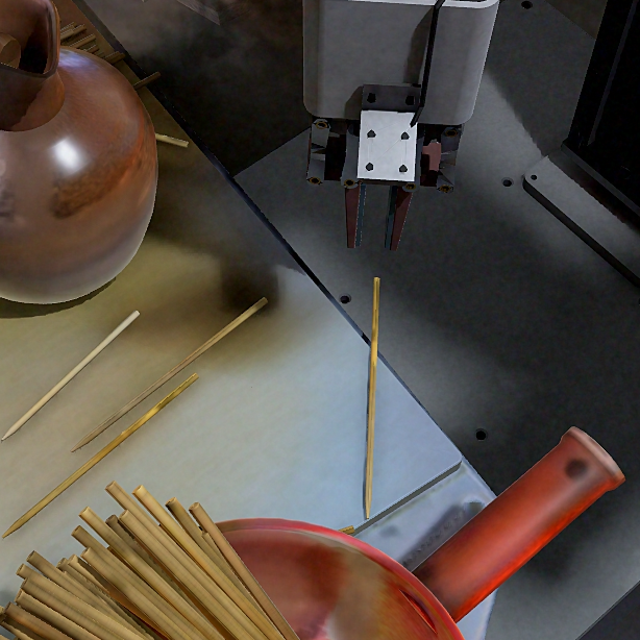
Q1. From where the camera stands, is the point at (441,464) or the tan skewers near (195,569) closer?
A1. tan skewers near (195,569)

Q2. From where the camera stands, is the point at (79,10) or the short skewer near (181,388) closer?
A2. short skewer near (181,388)

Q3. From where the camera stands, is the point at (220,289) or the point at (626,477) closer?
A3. point at (220,289)

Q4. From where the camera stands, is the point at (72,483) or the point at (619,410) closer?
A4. point at (72,483)

